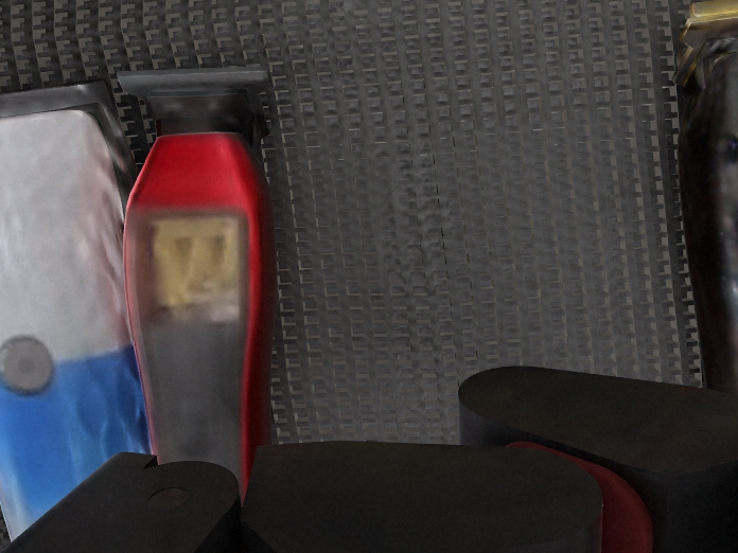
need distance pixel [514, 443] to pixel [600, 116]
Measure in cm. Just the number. 12.2
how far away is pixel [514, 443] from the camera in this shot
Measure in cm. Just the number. 13.1
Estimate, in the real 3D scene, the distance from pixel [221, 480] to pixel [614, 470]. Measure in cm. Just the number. 6.2
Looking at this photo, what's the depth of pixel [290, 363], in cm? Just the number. 22.7
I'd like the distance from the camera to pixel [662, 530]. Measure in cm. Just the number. 11.6
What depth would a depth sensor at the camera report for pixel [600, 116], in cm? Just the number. 21.6
